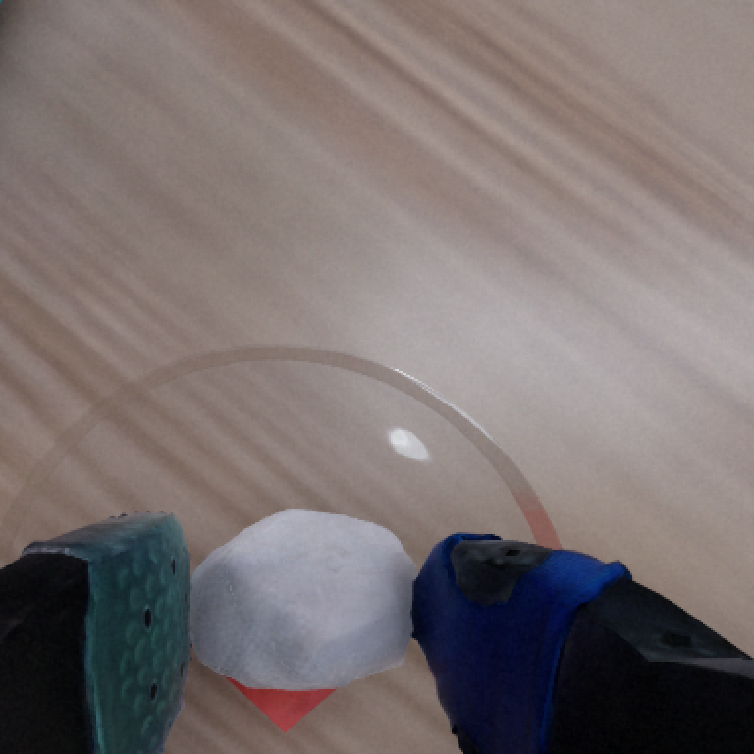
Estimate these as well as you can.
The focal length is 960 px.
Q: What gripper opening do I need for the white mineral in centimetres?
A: About 2.7 cm.
